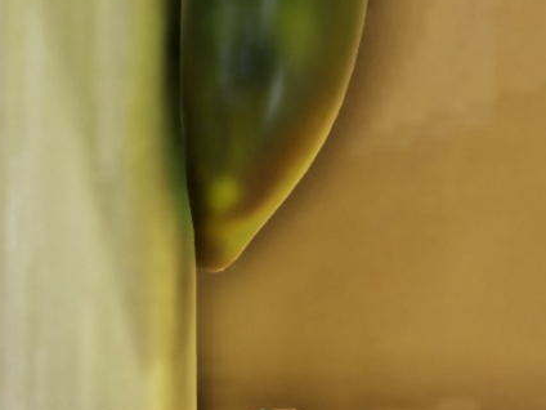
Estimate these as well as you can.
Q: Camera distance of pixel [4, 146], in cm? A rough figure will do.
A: 11 cm
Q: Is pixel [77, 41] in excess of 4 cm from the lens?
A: Yes
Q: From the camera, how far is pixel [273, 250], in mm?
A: 123 mm
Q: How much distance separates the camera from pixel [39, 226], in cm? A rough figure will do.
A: 11 cm
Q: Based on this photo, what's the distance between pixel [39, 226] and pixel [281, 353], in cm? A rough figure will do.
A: 3 cm
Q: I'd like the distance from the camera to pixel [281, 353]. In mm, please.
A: 124 mm
